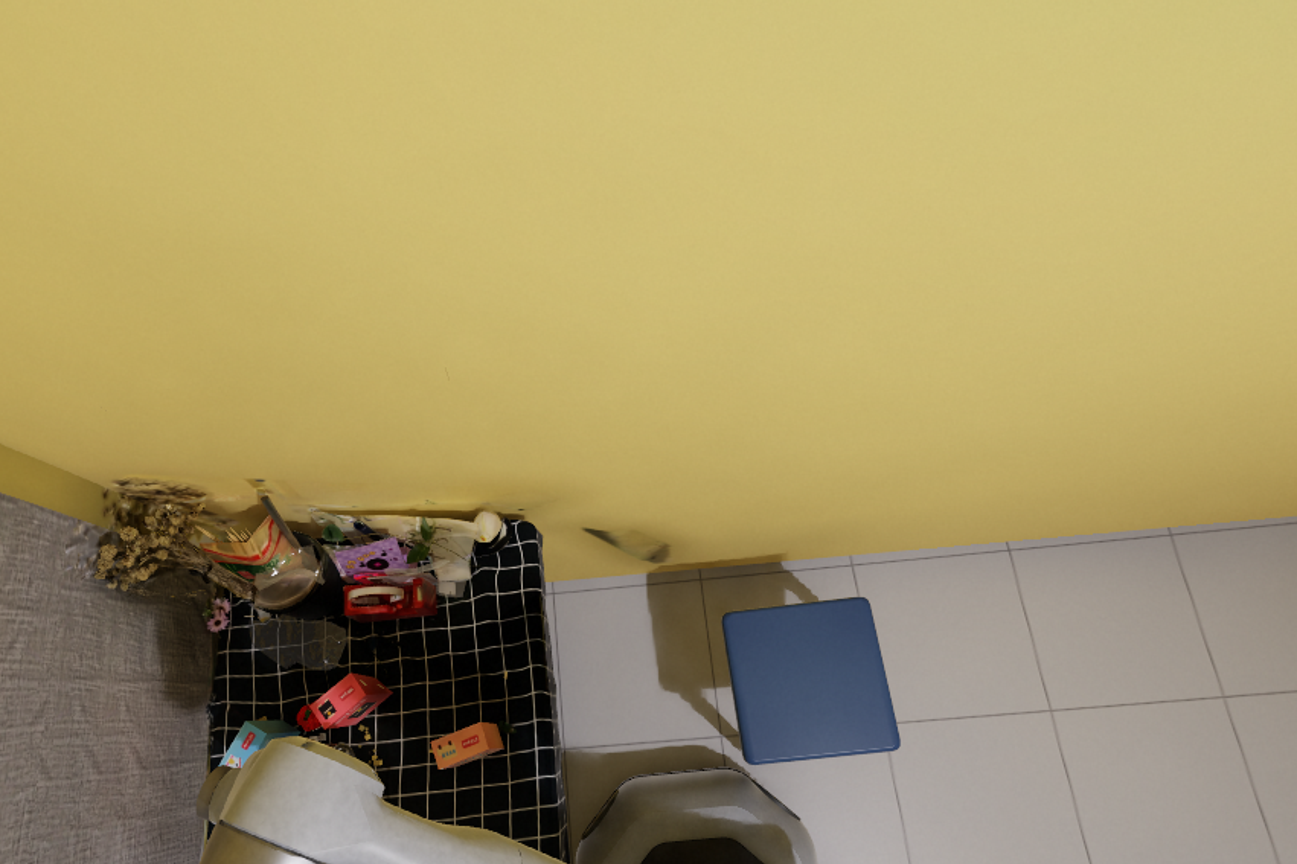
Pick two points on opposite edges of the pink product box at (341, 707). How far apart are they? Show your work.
Actual size ≈ 11.2 cm
Edge pixels: (321, 724), (376, 679)
Size in pixels = sqrt((376 - 321)^2 + (724 - 679)^2) = 71 px
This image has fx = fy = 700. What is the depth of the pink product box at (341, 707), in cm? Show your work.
Distance from the camera = focal length * actual size / size in pixels = 700 * 11.2 / 71 = 110.4 cm
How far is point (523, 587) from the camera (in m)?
1.177
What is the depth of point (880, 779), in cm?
171.3
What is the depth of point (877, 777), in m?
1.715
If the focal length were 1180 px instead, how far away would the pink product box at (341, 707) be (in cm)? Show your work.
Distance from the camera = focal length * actual size / size in pixels = 1180 * 11.2 / 71 = 186.1 cm
